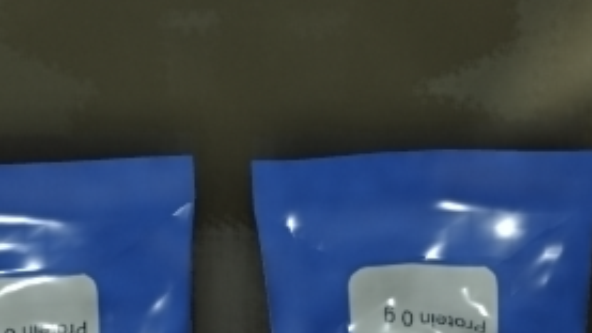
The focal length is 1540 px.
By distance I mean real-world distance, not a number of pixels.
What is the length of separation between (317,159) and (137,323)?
0.036 metres

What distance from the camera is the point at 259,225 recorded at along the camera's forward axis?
0.735 ft

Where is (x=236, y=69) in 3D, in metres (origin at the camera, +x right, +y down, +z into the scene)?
(-0.009, -0.014, 0.221)

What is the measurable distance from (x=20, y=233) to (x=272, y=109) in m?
0.041

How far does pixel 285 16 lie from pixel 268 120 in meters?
0.016

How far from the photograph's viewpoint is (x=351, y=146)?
0.742 feet

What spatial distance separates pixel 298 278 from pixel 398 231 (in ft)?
0.053

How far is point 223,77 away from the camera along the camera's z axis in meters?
0.222

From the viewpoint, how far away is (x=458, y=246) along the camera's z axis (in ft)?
0.737

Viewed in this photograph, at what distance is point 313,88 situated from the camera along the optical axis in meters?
0.223

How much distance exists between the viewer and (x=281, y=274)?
225 mm

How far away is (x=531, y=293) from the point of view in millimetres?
224

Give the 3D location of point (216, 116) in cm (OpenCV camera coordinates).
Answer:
(-1.2, -0.7, 22.4)

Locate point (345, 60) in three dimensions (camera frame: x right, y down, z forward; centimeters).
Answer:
(0.7, -1.5, 22.1)

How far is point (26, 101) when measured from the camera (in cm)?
22.2

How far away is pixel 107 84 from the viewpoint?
0.222 meters
